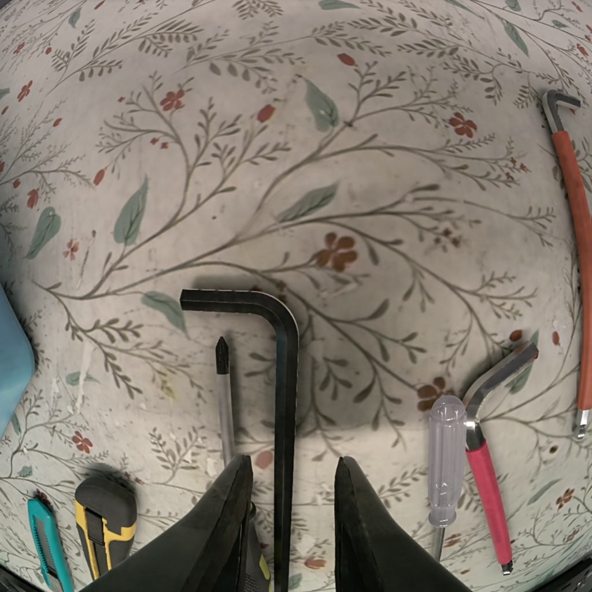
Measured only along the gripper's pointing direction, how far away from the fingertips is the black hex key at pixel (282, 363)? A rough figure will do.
3 centimetres.
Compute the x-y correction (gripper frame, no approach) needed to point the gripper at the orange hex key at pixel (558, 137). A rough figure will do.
14 centimetres to the right and 13 centimetres up.
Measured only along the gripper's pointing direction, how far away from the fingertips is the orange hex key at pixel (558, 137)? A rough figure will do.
7 centimetres.
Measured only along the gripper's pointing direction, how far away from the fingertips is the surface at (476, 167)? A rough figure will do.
7 centimetres.
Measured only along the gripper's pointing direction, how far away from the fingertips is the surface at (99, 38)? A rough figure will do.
10 centimetres.
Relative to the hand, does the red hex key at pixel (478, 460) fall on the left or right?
Right.
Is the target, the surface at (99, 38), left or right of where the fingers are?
Left.
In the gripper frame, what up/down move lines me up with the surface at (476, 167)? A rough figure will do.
10 centimetres up.
